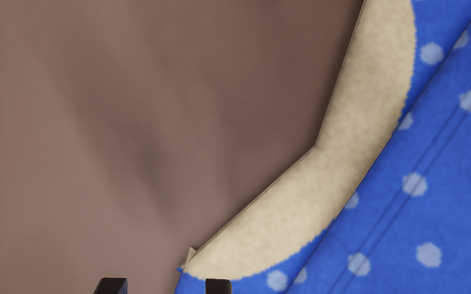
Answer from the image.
How do I reposition the tool tip sideways and up or down so it's aimed at the point at (96, 160)? Left by 0.036 meters / up by 0.036 meters
How do I reposition the tool tip sideways and up or down so it's aimed at the point at (255, 89)? Right by 0.032 meters / up by 0.066 meters
How do I reposition the tool tip sideways and up or down so it's aimed at the point at (60, 183)? Left by 0.052 meters / up by 0.026 meters
